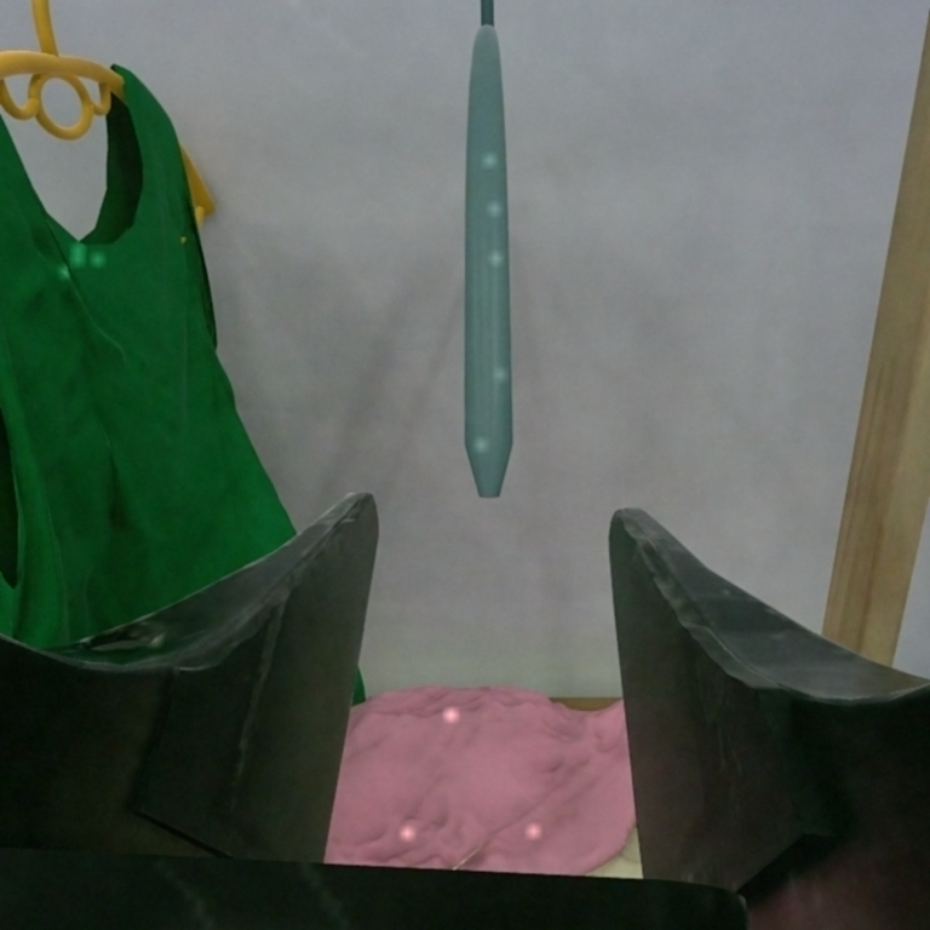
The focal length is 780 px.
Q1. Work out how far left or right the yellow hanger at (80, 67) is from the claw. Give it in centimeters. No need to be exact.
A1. Left: 19 cm

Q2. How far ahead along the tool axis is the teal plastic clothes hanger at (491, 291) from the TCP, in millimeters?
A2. 73 mm

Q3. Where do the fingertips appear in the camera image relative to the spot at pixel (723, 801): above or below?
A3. Above

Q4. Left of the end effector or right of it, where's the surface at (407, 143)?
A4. Left

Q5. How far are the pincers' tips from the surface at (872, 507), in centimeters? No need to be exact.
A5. 31 cm

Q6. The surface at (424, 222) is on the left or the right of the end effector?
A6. Left

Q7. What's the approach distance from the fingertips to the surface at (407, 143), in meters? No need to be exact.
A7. 0.40 m

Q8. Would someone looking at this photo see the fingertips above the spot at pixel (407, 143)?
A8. No

